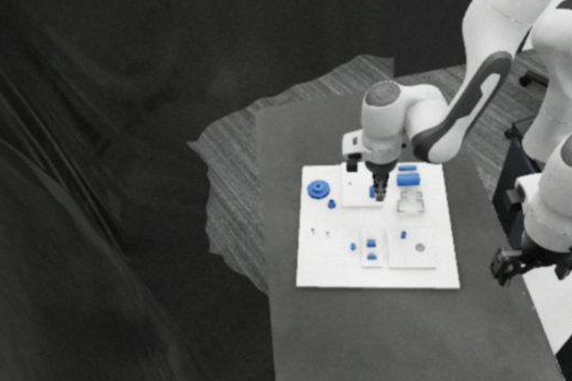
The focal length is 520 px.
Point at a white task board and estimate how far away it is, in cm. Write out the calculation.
Location: (380, 221)
Edge pixels: (299, 225), (450, 225)
Apparent span = 450 - 299 = 151 px
Real span ≈ 38.4 cm
Depth = focal length × real span / apparent span = 520 × 38.4 / 151 = 132.2 cm
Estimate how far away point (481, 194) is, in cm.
136.1
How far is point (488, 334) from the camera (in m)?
1.144
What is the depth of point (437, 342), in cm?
115.3
